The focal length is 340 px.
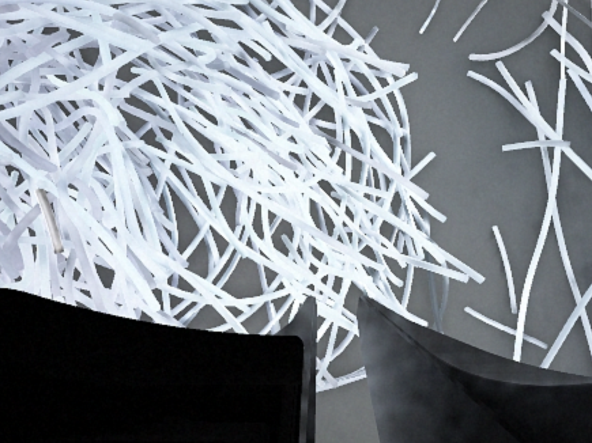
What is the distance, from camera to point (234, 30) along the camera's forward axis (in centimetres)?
24.8

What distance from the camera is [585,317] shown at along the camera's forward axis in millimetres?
259

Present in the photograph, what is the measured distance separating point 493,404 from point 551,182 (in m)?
0.281

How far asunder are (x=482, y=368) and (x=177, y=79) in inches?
8.31

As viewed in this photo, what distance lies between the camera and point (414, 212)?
0.264 metres

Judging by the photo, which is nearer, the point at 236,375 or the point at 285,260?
the point at 236,375

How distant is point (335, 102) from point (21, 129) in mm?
199

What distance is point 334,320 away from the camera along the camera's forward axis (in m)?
0.207

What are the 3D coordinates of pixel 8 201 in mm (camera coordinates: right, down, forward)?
(-170, -11, 206)

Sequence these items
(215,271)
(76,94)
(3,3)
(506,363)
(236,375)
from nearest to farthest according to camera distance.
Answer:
(236,375), (506,363), (3,3), (76,94), (215,271)

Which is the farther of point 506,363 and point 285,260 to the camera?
point 285,260

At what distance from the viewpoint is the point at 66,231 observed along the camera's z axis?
0.815ft

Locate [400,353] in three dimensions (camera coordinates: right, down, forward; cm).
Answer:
(2.3, 2.9, 7.4)

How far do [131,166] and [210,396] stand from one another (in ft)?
0.664

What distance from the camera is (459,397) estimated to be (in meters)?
0.048

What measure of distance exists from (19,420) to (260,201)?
0.164 m

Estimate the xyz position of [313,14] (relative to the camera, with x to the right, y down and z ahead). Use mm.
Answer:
(15, -163, 272)

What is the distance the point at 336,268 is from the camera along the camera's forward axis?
0.737 feet

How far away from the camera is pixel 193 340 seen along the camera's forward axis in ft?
0.058

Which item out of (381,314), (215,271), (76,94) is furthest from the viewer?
(215,271)

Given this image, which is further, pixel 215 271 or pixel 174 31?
pixel 215 271

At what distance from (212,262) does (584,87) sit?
32.3 centimetres

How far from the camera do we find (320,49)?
0.697 feet
